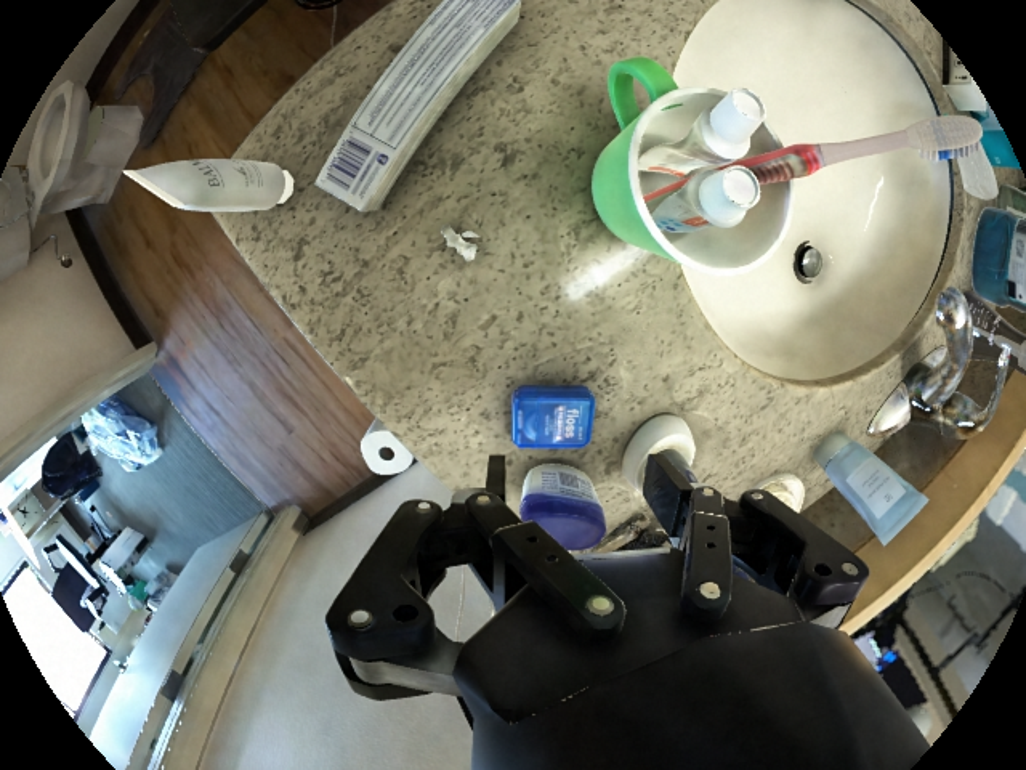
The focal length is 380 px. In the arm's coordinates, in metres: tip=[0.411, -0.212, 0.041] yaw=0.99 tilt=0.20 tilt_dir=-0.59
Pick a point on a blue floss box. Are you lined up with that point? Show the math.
Blue floss box: at (544, 409)
Where the gripper would land: (559, 402)
Gap right in the picture ≈ -0.010 m
Gap up in the picture ≈ -0.005 m
Picture right, in the arm's axes = (cos(yaw), sin(yaw)) = (cos(0.99), sin(0.99)) = (0.549, 0.836)
Picture up, in the arm's axes = (-sin(yaw), cos(yaw)) = (-0.836, 0.549)
Move = gap right · picture right + gap up · picture up = -0.010 · (0.549, 0.836) + (-0.005) · (-0.836, 0.549) = (-0.001, -0.011) m
Target = tip + move = (0.411, -0.212) + (-0.001, -0.011) = (0.410, -0.223) m
Distance to move = √((-0.001)² + (-0.011)²) = 0.011 m
Lined up (within 0.02 m)? 0.011 < 0.02, so yes
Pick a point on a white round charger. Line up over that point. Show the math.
White round charger: at (635, 459)
Where the gripper would land: (559, 402)
Gap right in the picture ≈ 0.056 m
Gap up in the picture ≈ -0.041 m
Picture right, in the arm's axes = (cos(yaw), sin(yaw)) = (cos(0.99), sin(0.99)) = (0.549, 0.836)
Picture up, in the arm's axes = (-sin(yaw), cos(yaw)) = (-0.836, 0.549)
Move = gap right · picture right + gap up · picture up = 0.056 · (0.549, 0.836) + (-0.041) · (-0.836, 0.549) = (0.065, 0.024) m
Target = tip + move = (0.411, -0.212) + (0.065, 0.024) = (0.476, -0.188) m
Distance to move = √(0.065² + 0.024²) = 0.069 m
Lined up already (within 0.02 m)? 0.069 ≥ 0.02, so no
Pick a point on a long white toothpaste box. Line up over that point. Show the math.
Long white toothpaste box: at (459, 53)
Where the gripper would land: (559, 402)
Gap right in the picture ≈ -0.061 m
Gap up in the picture ≈ 0.195 m
Picture right, in the arm's axes = (cos(yaw), sin(yaw)) = (cos(0.99), sin(0.99)) = (0.549, 0.836)
Picture up, in the arm's axes = (-sin(yaw), cos(yaw)) = (-0.836, 0.549)
Move = gap right · picture right + gap up · picture up = -0.061 · (0.549, 0.836) + 0.195 · (-0.836, 0.549) = (-0.197, 0.056) m
Target = tip + move = (0.411, -0.212) + (-0.197, 0.056) = (0.214, -0.156) m
Distance to move = √((-0.197)² + 0.056²) = 0.205 m
Lined up already (within 0.02 m)? 0.205 ≥ 0.02, so no
